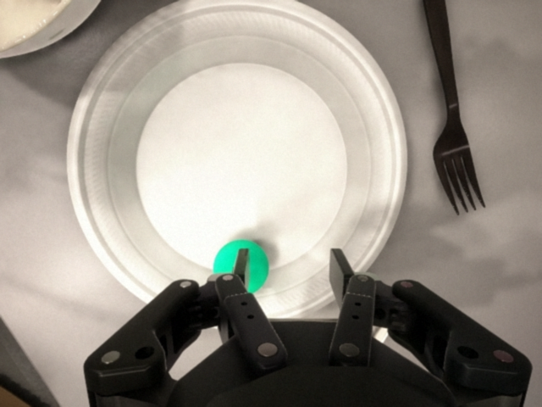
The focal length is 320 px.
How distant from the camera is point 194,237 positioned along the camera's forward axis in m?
0.247

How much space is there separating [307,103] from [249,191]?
76 millimetres

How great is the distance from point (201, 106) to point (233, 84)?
27 millimetres

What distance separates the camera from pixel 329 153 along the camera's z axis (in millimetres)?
236

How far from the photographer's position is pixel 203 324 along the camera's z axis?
14.6 centimetres

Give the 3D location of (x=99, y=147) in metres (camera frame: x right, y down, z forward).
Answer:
(-0.112, -0.036, 0.211)

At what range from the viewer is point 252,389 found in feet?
0.213

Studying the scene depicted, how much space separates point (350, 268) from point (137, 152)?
0.541 feet

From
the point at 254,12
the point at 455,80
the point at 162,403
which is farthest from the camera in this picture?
the point at 455,80

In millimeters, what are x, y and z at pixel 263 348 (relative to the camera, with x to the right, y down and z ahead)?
(-2, 44, 99)

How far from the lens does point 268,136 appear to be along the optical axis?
23.1 cm

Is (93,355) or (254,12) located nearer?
(93,355)

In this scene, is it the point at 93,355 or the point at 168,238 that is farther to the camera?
the point at 168,238

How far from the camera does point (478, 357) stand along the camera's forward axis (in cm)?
10.1

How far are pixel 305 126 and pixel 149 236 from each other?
140mm

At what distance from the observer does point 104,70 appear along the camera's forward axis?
0.634ft

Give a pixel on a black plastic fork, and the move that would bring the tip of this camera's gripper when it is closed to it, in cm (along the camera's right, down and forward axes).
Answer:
[437,11], offset (9.9, -16.4, 1.4)

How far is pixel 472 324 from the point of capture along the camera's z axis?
4.62 inches
